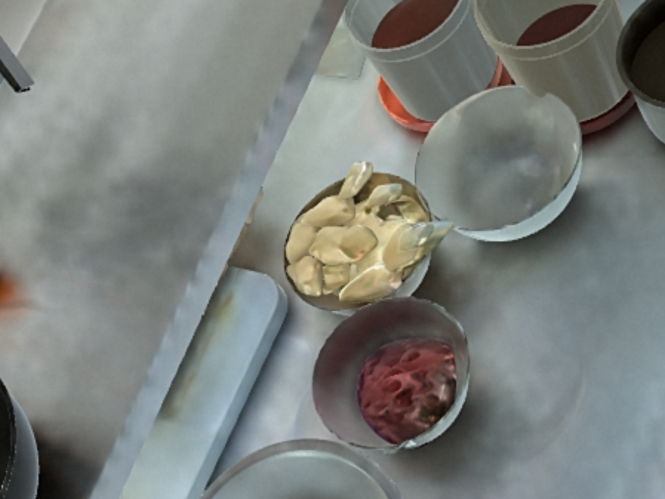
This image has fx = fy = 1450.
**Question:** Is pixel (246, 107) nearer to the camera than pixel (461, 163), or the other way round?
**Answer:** pixel (246, 107)

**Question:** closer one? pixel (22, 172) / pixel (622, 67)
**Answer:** pixel (22, 172)

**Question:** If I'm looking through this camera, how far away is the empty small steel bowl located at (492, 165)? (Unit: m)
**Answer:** 1.63 m

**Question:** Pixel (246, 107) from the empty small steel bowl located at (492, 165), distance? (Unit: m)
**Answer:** 0.52 m

